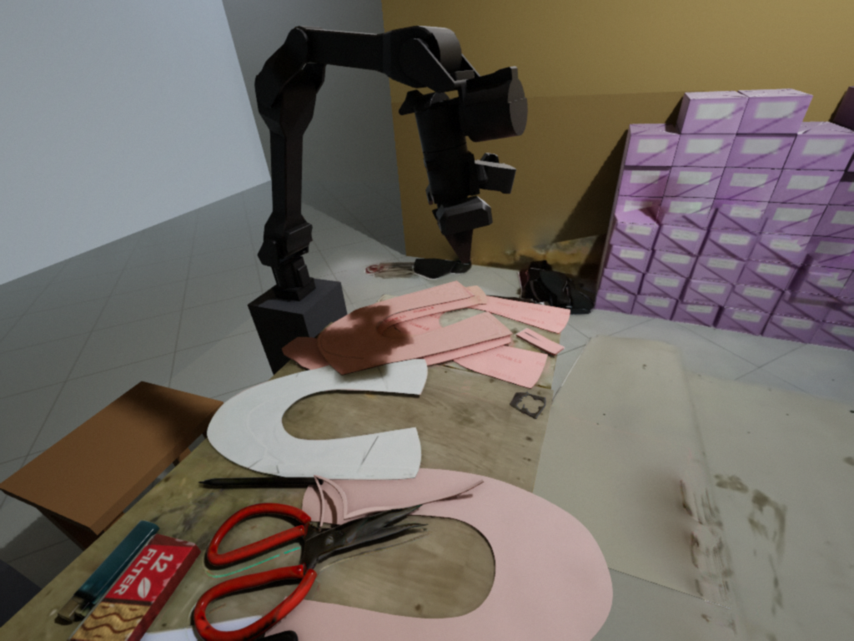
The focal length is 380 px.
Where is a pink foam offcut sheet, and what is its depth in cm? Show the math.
Pixel: (399, 318)
Edges: (377, 328), (473, 297)
Size in the image = sqrt((473 - 377)^2 + (328 - 297)^2) = 101 px
True size ≈ 19.8 cm
Distance from the camera = focal length * true size / size in the image = 380 * 19.8 / 101 = 74.5 cm
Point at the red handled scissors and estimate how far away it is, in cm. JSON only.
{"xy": [325, 537], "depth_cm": 37.1}
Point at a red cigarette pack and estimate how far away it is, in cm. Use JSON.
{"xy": [178, 556], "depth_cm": 35.7}
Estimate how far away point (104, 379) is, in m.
1.59
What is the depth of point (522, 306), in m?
0.72
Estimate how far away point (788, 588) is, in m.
0.83
